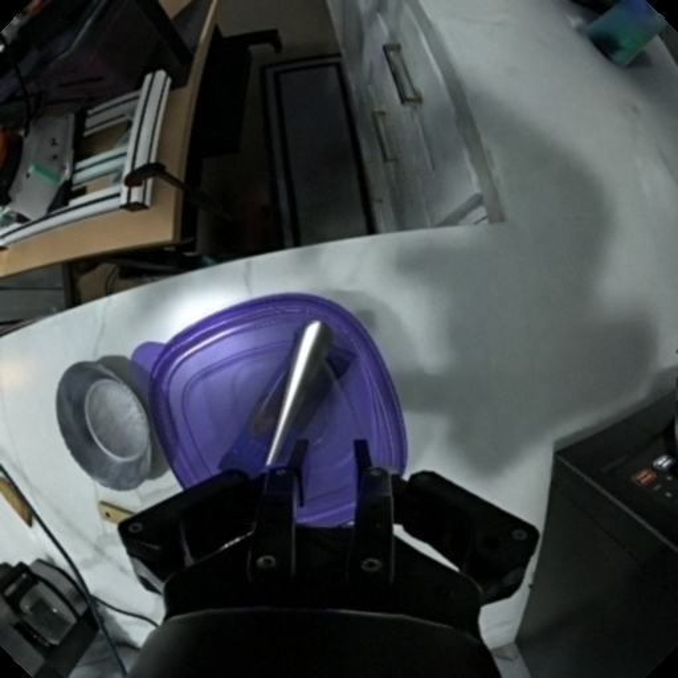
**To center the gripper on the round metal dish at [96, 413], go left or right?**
Left.

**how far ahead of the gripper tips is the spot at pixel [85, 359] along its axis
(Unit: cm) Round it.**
9cm.

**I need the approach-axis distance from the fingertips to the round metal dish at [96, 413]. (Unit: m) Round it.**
0.09m.

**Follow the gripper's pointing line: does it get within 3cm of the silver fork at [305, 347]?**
No.

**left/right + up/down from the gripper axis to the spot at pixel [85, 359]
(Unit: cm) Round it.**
Left: 26cm, then up: 3cm.

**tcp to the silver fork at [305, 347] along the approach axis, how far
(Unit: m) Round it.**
0.03m.

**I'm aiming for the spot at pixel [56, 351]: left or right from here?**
Left.

